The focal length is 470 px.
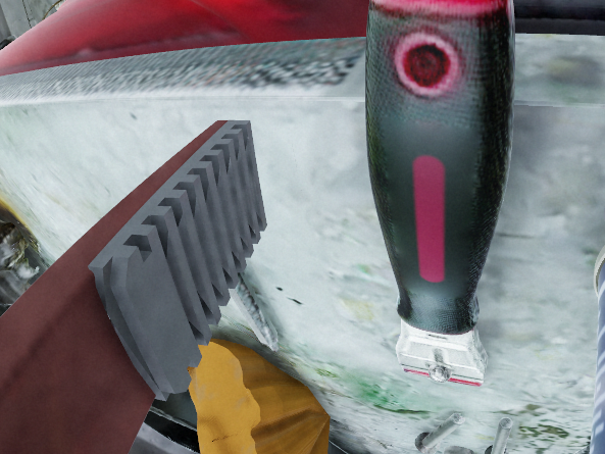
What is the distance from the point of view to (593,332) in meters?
0.148

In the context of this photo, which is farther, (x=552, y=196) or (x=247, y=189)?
(x=552, y=196)

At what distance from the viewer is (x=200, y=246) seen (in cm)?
6.1

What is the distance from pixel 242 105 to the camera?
0.449ft

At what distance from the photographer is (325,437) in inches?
12.67

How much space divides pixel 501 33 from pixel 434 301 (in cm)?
8.5

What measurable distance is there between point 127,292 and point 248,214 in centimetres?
3.5

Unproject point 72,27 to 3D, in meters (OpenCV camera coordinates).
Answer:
(-0.255, -0.196, 0.438)

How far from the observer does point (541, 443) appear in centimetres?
25.3

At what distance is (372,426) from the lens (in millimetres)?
331

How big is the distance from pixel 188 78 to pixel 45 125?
10.0cm

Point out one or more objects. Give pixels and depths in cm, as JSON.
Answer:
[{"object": "orange rag", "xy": [268, 407], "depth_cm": 25.4}]

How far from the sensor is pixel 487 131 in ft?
0.271

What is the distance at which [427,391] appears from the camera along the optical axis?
0.240 m

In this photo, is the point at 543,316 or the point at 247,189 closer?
the point at 247,189

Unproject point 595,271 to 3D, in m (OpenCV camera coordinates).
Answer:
(0.085, 0.016, 0.121)

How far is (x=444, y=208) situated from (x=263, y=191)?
7.7cm

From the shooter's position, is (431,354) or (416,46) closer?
(416,46)
